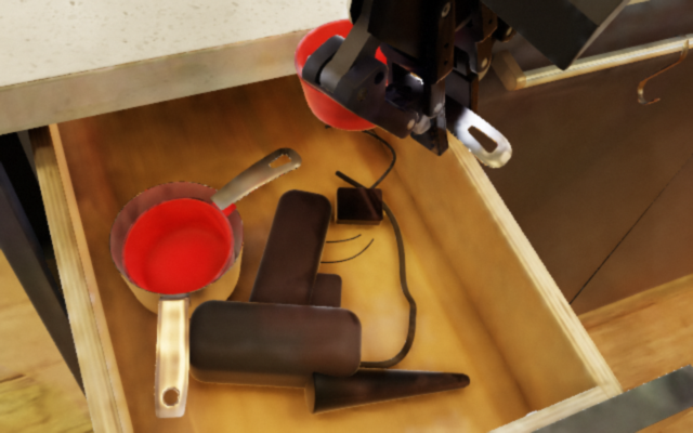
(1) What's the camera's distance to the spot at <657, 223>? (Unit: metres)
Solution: 1.021
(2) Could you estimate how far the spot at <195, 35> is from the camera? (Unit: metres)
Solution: 0.401
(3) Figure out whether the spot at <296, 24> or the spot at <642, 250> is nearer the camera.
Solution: spot at <296, 24>
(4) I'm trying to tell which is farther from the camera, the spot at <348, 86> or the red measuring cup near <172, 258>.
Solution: red measuring cup near <172, 258>
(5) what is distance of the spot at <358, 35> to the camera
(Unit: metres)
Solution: 0.262
